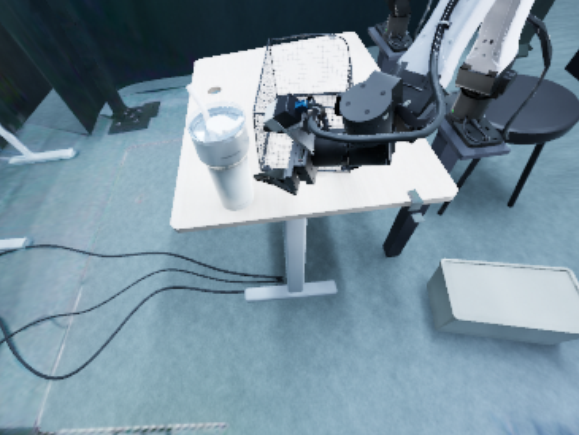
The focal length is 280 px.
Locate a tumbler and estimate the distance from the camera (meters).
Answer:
(222,154), 0.457 meters

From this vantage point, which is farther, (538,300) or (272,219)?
(538,300)

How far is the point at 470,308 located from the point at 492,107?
0.668 m

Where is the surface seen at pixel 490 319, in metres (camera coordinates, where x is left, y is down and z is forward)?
(-0.562, 0.297, 0.899)

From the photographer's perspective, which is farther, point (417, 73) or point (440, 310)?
point (440, 310)

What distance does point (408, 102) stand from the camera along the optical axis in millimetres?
410

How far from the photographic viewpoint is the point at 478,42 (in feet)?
1.821

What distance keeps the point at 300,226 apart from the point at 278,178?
0.304 meters

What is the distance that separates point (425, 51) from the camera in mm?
395

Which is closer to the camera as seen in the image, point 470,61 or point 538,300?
point 470,61

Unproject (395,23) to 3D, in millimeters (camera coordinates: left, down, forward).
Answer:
(-314, -604, 947)

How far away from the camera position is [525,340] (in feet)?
3.310

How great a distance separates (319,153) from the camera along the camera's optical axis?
43.3cm

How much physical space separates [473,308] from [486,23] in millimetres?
742

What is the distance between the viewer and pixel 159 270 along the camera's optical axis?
1.162 metres

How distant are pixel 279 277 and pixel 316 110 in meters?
0.864

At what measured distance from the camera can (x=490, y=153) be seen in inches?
26.20

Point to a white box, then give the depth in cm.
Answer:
[506, 300], 93.4 cm

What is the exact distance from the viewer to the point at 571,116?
1014 mm
